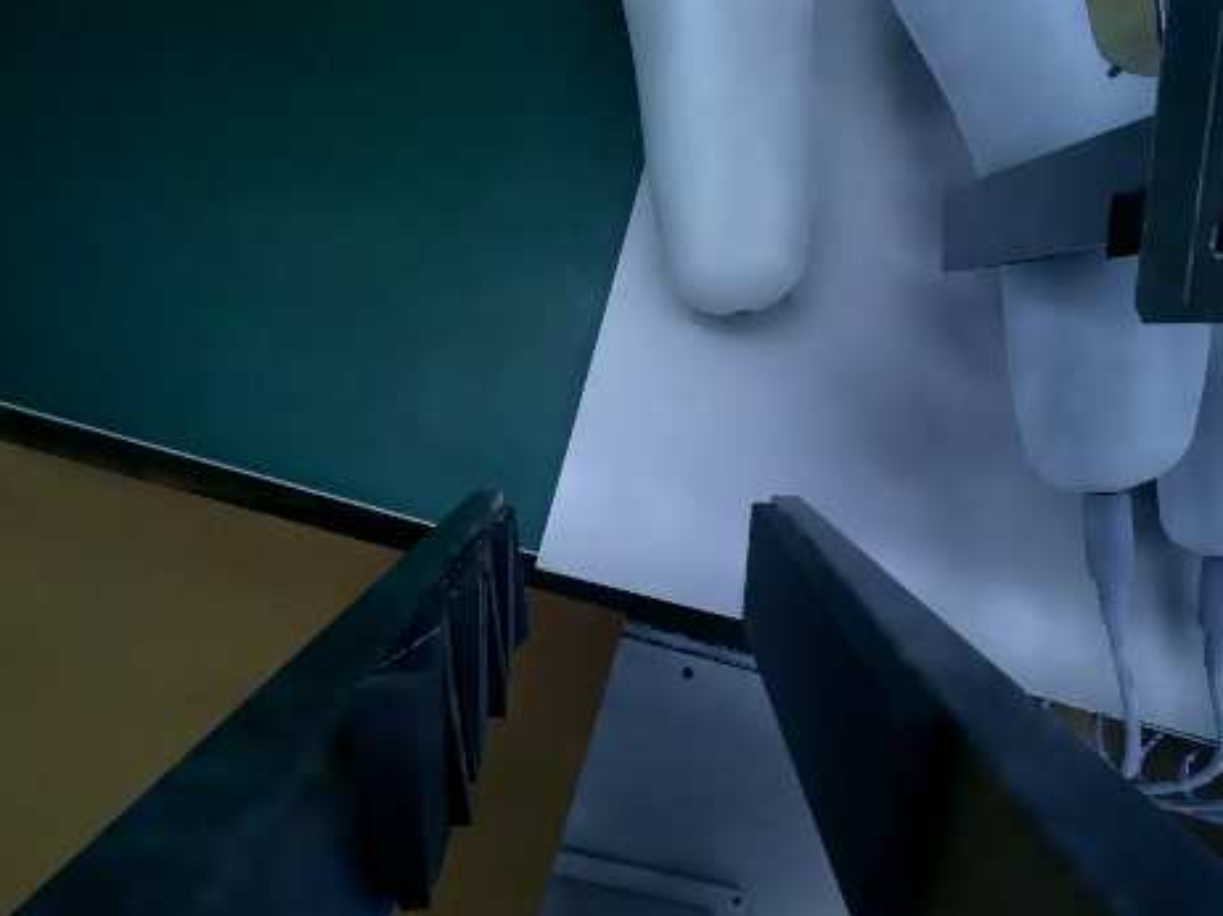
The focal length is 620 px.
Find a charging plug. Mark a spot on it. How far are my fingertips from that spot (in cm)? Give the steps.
Where the fingertips would meet: pixel (636, 564), depth ≈ 8.7 cm
Charging plug: pixel (1099, 512), depth ≈ 16.6 cm
Forward = object depth - fingertip depth = 16.6 - 8.7 = 7.9 cm
Right of the fingertips ≈ 12.5 cm
Down from the fingertips ≈ -0.8 cm
Straight-line distance = √(forward² + right² + down²) = √(7.9² + 12.5² + (-0.8)²) = 14.8 cm
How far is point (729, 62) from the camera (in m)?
0.151
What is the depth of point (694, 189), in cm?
15.9
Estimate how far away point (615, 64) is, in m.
0.194
